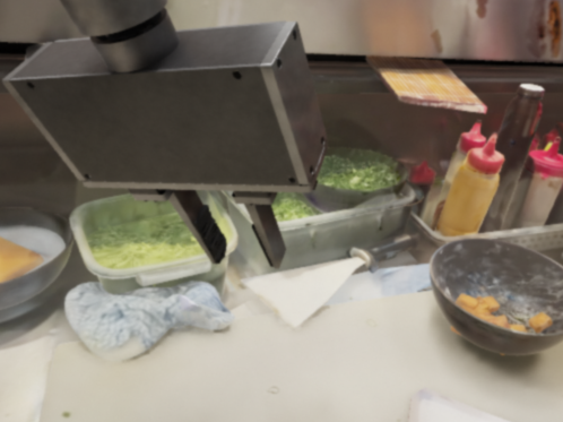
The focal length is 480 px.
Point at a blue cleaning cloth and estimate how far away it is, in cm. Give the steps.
Position in the image: (111, 332)
Endpoints: (69, 321), (233, 319)
Size in the image = sqrt((233 - 69)^2 + (321 - 319)^2) = 164 px
Physical size: about 16.4 cm
Distance from the camera = focal length * physical size / size in the image = 480 * 16.4 / 164 = 48.0 cm
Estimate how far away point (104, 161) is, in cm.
30.0
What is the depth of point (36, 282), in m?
0.531
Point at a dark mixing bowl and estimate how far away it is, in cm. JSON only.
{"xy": [520, 268], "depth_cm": 59.7}
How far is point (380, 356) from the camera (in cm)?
50.4
